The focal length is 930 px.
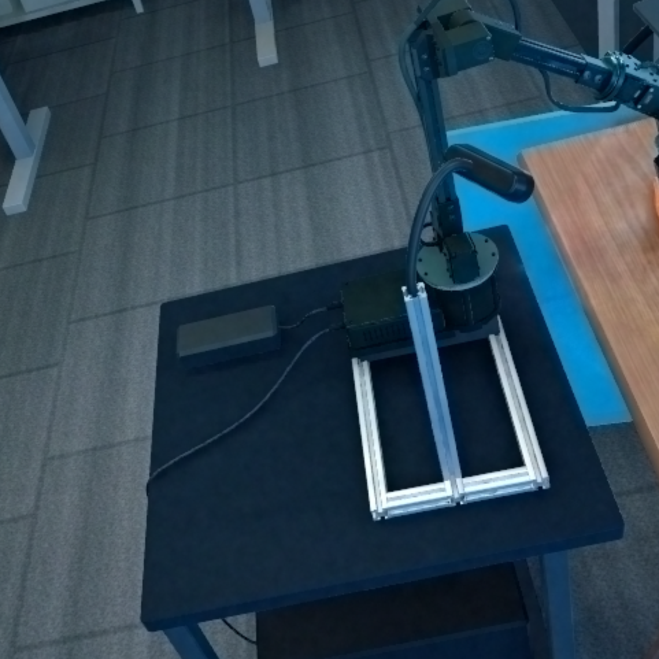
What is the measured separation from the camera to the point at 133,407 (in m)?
2.324

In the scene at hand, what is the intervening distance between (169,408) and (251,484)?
0.186 metres

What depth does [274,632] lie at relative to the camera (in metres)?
1.256

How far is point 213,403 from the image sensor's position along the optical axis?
47.77 inches

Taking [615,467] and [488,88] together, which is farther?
[488,88]

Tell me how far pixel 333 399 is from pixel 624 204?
1.601 ft

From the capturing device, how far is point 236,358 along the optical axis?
4.136ft

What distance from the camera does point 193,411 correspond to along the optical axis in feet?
3.970

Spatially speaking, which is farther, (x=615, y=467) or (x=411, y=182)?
(x=411, y=182)

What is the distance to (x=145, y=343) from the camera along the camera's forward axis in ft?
8.172

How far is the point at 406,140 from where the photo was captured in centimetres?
292.2

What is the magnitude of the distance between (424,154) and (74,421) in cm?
130.6

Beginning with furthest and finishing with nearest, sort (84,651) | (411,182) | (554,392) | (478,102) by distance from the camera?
(478,102) > (411,182) > (84,651) > (554,392)

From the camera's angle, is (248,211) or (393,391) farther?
(248,211)

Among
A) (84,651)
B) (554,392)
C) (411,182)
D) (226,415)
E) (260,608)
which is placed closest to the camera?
(260,608)

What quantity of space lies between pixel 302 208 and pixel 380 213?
24.8 centimetres

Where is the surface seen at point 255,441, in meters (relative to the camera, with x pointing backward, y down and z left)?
(-1.150, 0.138, 0.091)

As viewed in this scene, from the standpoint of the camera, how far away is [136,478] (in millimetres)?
2152

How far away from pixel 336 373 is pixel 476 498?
10.81 inches

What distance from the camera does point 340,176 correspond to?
285.9 centimetres

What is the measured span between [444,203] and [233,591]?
488 mm

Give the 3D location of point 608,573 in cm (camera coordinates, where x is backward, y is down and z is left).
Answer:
(-173.5, 45.2, -51.8)

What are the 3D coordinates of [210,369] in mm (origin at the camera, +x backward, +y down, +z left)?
(-1261, 54, 161)
